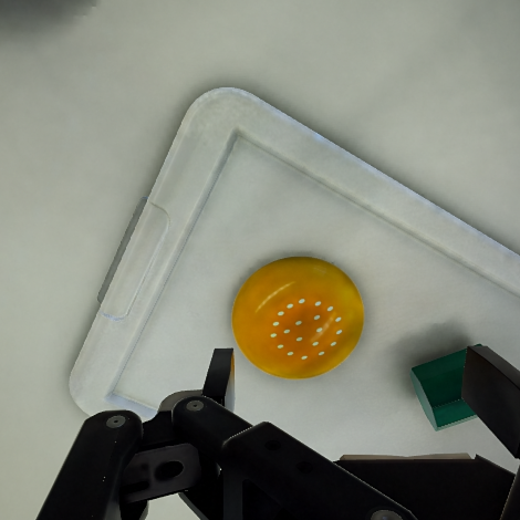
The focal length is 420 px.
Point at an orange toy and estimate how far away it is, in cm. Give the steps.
Location: (300, 330)
Opposite edges: (231, 318), (364, 318)
Apparent size = 364 − 231 = 133 px
Actual size ≈ 7.0 cm
Depth = focal length × actual size / apparent size = 420 × 7.0 / 133 = 22.1 cm
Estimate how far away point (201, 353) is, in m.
0.238
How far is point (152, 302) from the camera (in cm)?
22.2
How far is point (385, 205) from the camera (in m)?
0.207
